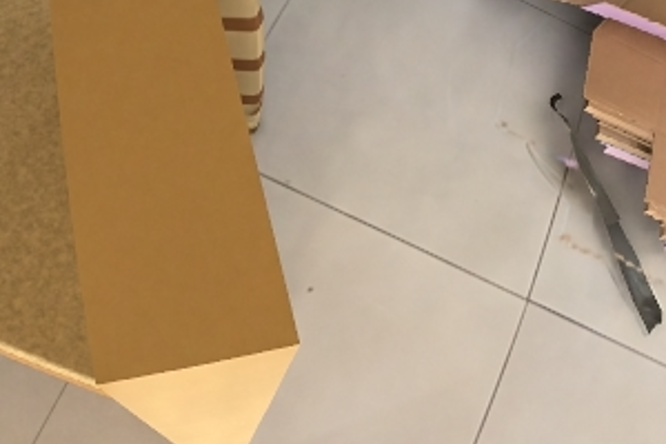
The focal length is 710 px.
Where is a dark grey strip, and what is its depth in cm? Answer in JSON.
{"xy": [644, 309], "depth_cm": 73.6}
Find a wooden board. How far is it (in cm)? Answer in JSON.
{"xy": [200, 263], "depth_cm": 10.1}
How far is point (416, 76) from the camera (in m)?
0.849
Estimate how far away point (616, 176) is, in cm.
80.8
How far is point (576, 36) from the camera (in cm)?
88.8
